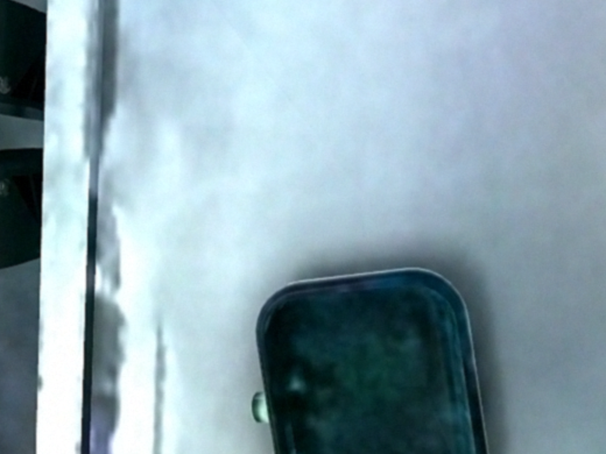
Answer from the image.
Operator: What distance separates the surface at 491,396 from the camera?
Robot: The camera is 4.1 inches from the surface at 491,396.
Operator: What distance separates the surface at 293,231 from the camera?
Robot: The camera is 4.3 inches from the surface at 293,231.
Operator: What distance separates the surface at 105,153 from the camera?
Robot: The camera is 4.5 inches from the surface at 105,153.
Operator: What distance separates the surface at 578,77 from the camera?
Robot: The camera is 3.7 inches from the surface at 578,77.
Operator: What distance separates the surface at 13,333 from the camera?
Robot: The camera is 9.8 inches from the surface at 13,333.
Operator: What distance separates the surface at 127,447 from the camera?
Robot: The camera is 4.8 inches from the surface at 127,447.
